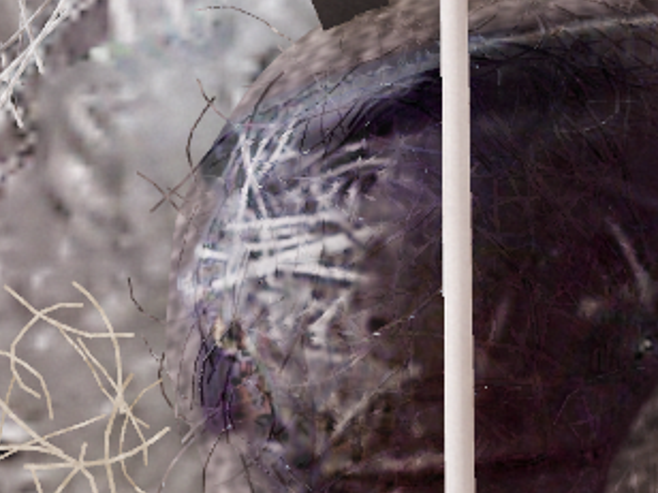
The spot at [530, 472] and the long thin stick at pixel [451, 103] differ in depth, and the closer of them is the long thin stick at pixel [451, 103].
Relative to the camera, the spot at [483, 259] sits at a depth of 49cm.
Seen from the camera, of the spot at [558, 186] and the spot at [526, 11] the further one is the spot at [526, 11].
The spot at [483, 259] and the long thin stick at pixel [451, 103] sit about 35cm from each other.
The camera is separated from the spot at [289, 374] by 54cm.
